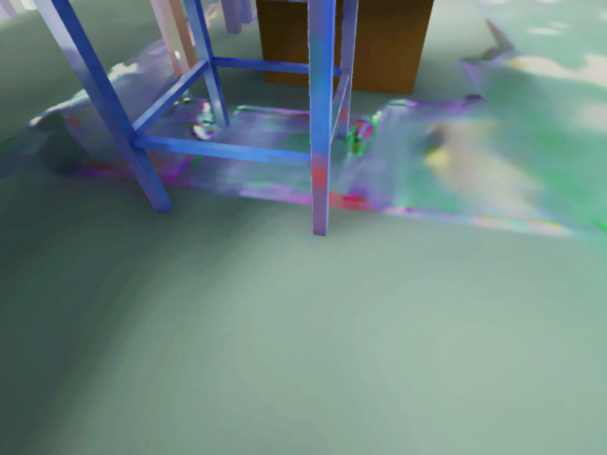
Which one is deeper in the image, the stool at (134, 140) or the spot at pixel (70, 12)?

The more distant is the stool at (134, 140).

Assess if the spot at pixel (326, 95) is at a larger distance from the camera than the spot at pixel (167, 203). Answer yes or no.

no

What's the z-distance of the spot at pixel (327, 67) from the camera?

Its depth is about 0.299 m.

Distance of the spot at pixel (316, 223) from the lens?

I'd estimate 0.478 m.

